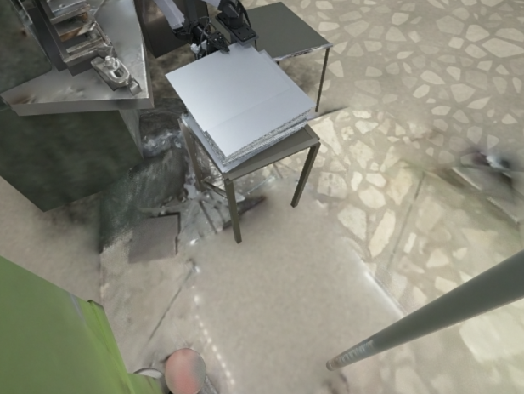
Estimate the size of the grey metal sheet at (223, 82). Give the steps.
Actual size ≈ 36.7 cm
Endpoints: (184, 103), (266, 61)
Apparent size = √((266 − 184)² + (103 − 61)²) = 92 px
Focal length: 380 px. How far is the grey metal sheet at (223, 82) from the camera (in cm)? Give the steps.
Distance from the camera = focal length × actual size / apparent size = 380 × 36.7 / 92 = 151.6 cm
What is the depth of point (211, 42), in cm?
152.0
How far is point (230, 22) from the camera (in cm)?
151.4
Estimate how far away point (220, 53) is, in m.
1.538
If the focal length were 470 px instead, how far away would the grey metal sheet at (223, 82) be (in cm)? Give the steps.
Distance from the camera = focal length × actual size / apparent size = 470 × 36.7 / 92 = 187.5 cm
